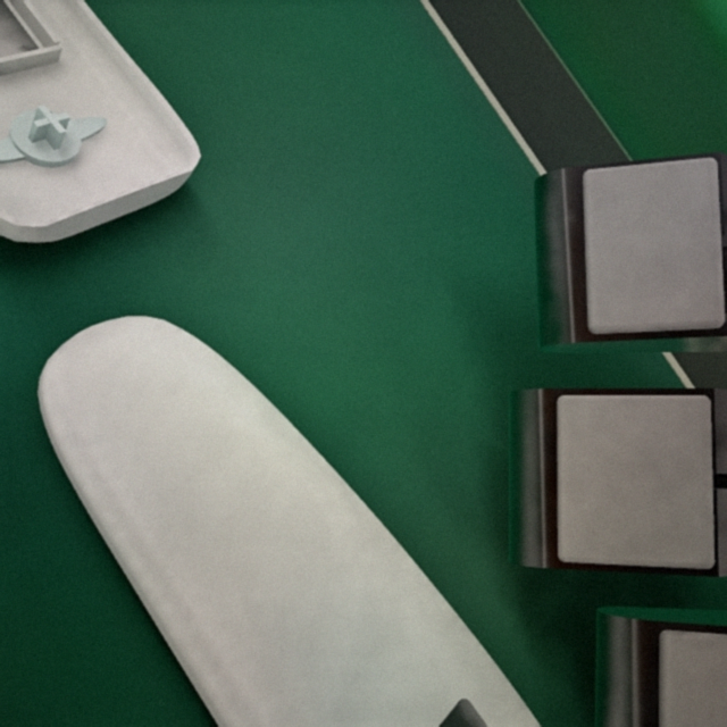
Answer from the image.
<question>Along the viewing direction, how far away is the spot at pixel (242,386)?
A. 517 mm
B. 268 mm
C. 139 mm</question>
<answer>C.</answer>
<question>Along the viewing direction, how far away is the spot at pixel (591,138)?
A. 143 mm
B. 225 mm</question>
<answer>B.</answer>
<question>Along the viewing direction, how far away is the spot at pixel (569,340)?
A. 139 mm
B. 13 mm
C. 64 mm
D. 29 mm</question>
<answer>A.</answer>
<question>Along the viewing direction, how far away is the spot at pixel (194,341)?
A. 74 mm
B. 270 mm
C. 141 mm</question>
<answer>C.</answer>
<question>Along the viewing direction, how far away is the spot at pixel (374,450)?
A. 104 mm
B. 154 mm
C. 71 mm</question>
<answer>B.</answer>
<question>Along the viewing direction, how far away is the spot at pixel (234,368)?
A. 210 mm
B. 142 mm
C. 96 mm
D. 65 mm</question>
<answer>B.</answer>
